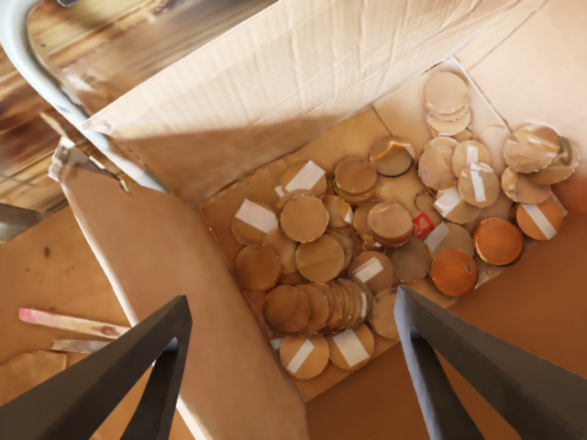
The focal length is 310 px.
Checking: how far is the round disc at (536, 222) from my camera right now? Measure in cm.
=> Roughly 32.7 centimetres from the viewpoint.
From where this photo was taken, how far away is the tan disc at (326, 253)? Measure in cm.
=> Roughly 31.8 centimetres from the viewpoint.
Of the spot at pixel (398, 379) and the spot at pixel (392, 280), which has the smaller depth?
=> I'd say the spot at pixel (398, 379).
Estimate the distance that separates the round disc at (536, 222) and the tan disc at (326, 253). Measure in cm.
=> I'd say 22.5 centimetres.
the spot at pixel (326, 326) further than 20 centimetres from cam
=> Yep.
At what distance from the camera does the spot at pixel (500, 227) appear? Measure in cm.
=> Approximately 32.7 centimetres.
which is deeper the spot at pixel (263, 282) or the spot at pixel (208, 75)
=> The spot at pixel (263, 282) is the farther one.
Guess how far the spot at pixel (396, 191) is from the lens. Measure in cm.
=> Estimated at 34.6 centimetres.
